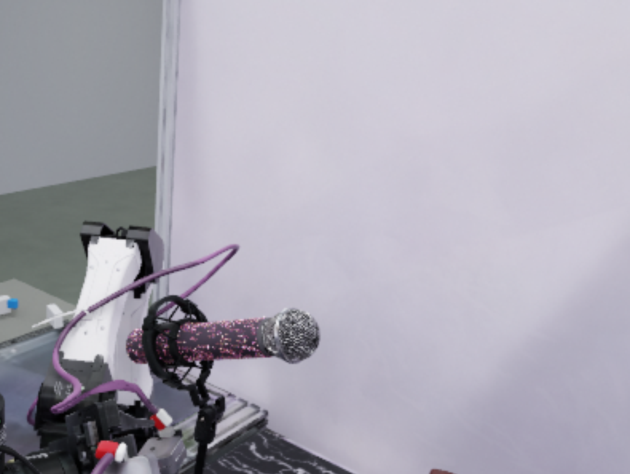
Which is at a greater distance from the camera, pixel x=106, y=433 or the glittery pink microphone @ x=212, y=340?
glittery pink microphone @ x=212, y=340

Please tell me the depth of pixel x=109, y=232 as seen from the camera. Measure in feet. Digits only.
3.5

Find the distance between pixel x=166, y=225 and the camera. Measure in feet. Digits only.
4.9

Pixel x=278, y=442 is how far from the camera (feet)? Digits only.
4.5

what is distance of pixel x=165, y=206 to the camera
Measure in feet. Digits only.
4.9

